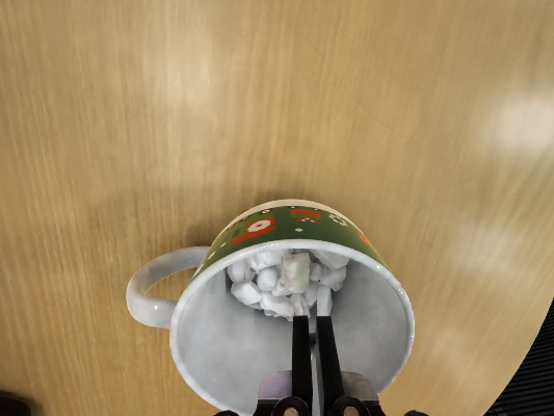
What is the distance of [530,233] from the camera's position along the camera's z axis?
0.198 meters

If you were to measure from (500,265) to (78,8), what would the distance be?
1.163ft

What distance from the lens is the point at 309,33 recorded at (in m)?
0.154

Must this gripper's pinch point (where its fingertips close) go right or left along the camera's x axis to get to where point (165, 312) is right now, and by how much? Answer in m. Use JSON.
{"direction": "left", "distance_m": 0.072}

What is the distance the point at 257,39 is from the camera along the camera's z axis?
15.6cm

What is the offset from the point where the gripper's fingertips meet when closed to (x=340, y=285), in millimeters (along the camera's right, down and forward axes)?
(32, -1, 67)

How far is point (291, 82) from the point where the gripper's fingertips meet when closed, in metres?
0.147

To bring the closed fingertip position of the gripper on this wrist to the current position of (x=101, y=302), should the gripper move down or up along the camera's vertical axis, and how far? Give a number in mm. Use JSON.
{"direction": "down", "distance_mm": 20}

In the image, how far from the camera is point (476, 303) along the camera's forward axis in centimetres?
22.5

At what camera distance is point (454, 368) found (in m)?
0.255

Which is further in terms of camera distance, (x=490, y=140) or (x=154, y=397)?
(x=154, y=397)

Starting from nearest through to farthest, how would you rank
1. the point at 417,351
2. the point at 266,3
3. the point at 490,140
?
the point at 266,3 → the point at 490,140 → the point at 417,351

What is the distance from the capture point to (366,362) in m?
0.151

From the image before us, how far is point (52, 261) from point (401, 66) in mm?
294

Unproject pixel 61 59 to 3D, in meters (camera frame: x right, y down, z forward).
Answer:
(-0.128, -0.089, 0.164)

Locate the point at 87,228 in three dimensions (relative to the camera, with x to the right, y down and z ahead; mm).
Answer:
(-141, 15, 204)

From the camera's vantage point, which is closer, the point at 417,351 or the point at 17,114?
the point at 17,114

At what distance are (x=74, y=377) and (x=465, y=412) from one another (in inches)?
16.52

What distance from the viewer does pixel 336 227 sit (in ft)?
0.412

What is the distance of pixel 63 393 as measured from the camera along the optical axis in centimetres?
27.0

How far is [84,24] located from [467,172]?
0.268 m

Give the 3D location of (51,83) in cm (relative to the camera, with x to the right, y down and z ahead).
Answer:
(-13.8, -7.7, 16.9)

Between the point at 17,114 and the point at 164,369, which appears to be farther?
the point at 164,369

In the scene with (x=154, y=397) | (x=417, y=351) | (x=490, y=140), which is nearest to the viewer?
(x=490, y=140)

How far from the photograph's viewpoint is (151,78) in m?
0.166

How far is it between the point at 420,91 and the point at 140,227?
223mm

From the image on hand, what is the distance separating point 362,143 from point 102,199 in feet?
0.628
